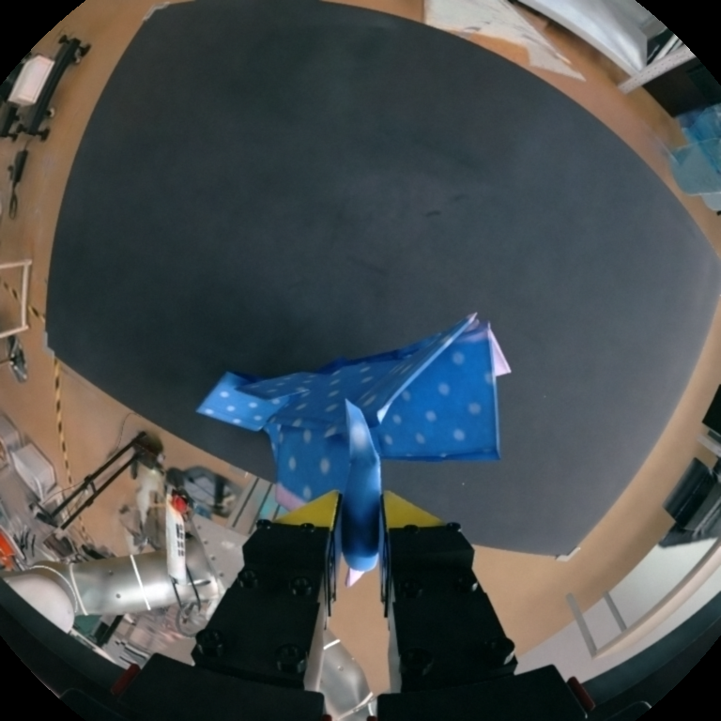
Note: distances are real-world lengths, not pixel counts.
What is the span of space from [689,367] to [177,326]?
2.744ft

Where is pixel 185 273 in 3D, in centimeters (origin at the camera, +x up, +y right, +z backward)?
(11.0, -22.1, -34.2)

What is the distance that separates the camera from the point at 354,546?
8.8 centimetres

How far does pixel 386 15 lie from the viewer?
226mm

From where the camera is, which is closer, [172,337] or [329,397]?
[329,397]

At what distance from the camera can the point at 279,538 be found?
0.062m

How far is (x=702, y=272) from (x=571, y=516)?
0.505 metres

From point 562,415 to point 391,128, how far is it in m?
0.431

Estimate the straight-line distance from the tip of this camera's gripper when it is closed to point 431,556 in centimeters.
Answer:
5.2

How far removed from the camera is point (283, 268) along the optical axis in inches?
13.24

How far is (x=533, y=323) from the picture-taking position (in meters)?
0.339

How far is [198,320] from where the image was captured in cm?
35.9

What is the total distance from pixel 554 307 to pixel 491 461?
0.225 m

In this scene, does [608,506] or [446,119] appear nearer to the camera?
[446,119]

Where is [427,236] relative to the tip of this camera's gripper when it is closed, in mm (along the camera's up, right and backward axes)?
(195, 73, -215)

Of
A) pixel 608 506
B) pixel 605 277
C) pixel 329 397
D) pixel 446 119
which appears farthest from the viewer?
pixel 608 506

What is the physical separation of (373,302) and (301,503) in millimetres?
231

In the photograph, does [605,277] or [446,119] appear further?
[605,277]

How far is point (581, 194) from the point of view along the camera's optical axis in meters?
0.286

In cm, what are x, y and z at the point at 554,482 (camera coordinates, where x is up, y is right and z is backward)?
(-19.4, 31.0, -40.7)

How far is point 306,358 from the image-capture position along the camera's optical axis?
36.6 cm

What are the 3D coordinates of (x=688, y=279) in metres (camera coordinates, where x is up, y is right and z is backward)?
(0.134, 0.540, -0.296)

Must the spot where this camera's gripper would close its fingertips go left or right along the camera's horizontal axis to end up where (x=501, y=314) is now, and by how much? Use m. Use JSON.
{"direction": "right", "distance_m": 0.165}

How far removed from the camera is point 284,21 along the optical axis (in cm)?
23.1

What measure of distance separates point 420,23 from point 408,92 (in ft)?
0.434

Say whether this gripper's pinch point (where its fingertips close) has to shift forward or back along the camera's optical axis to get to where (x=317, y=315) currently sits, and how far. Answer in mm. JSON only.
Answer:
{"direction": "forward", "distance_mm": 247}

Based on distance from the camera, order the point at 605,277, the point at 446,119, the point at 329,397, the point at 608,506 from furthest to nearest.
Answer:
1. the point at 608,506
2. the point at 605,277
3. the point at 446,119
4. the point at 329,397
